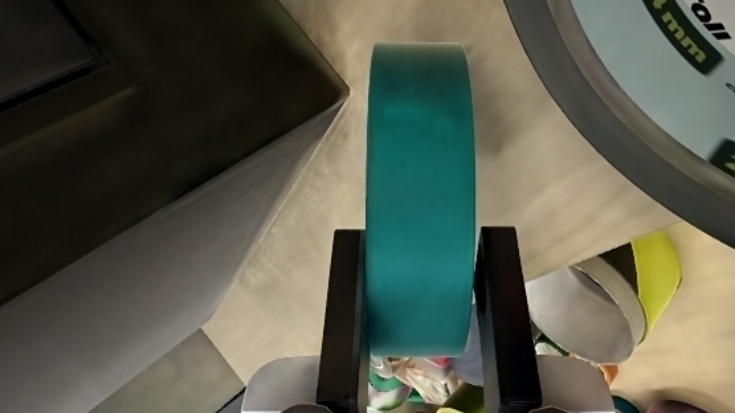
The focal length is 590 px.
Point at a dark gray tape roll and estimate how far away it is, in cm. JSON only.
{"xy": [665, 106], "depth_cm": 7.6}
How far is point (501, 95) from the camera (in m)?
0.158
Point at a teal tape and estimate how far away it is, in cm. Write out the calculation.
Pixel: (436, 309)
Edges: (420, 42), (420, 357)
Apparent span = 357 - 42 = 315 px
Physical span ≈ 6.4 cm
Distance from the camera = focal length · physical span / apparent span = 590 · 6.4 / 315 = 12.0 cm
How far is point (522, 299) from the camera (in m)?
0.107
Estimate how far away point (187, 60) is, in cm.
18.3
